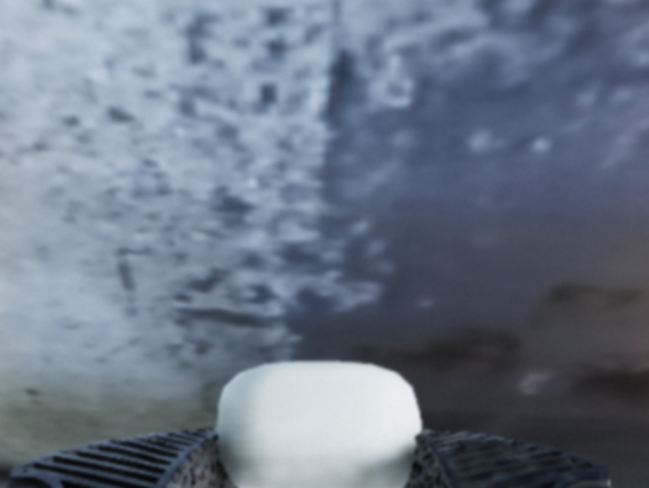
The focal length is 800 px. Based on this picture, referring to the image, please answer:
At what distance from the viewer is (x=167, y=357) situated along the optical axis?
1.037 ft

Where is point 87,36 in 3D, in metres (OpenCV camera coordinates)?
(-0.052, -0.046, 0.178)

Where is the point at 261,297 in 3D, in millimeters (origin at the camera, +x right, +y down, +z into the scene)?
(-21, 17, 273)

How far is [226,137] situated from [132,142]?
0.081 ft

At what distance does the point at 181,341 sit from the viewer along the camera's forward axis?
304 mm

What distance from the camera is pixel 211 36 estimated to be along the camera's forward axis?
176 mm

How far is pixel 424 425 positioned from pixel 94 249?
179mm

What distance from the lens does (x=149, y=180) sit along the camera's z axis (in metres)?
0.221

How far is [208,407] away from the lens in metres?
0.357

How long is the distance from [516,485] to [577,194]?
4.50 inches

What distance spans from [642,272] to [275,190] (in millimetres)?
119

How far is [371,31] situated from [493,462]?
9.2 centimetres

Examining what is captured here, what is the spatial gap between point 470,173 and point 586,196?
3.4 cm

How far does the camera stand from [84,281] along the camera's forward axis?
10.61 inches

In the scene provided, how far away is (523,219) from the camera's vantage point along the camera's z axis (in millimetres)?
228

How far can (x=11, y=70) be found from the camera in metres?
0.188

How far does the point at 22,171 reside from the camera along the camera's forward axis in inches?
8.68

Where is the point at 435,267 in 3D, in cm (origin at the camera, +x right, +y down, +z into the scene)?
(3.5, 0.7, 25.2)
